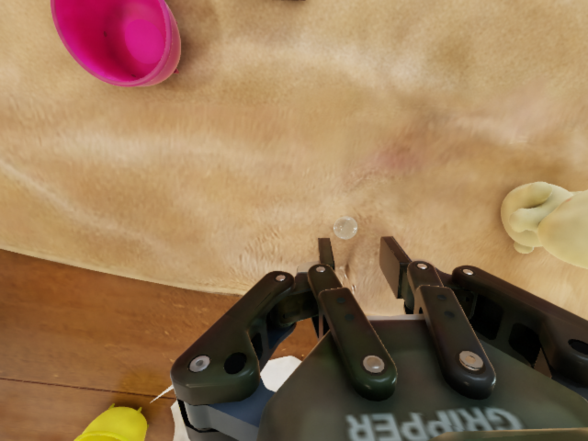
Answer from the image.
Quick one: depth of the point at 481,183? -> 19.2 cm from the camera.
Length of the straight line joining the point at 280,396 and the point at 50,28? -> The distance is about 25.1 cm.
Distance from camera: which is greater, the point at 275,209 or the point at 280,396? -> That would be the point at 275,209.
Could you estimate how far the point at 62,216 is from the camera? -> Its depth is about 22.1 cm.
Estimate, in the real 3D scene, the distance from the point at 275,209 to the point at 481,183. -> Looks like 16.3 cm.
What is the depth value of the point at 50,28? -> That's 18.2 cm.
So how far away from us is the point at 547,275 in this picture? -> It's roughly 20.4 cm from the lens.
